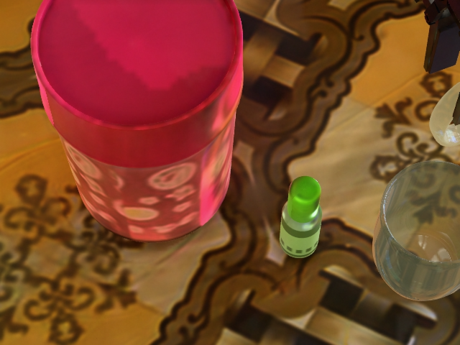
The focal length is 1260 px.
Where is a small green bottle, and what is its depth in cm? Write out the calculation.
Pixel: (304, 246)
Edge pixels: (280, 228), (319, 232)
Apparent span = sqrt((319 - 280)^2 + (232 - 228)^2) = 39 px
Physical span: about 2.8 cm
Depth = focal length * physical span / apparent span = 1260 * 2.8 / 39 = 90.5 cm
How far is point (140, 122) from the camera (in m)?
0.746
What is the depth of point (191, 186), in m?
0.838
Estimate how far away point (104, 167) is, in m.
0.799
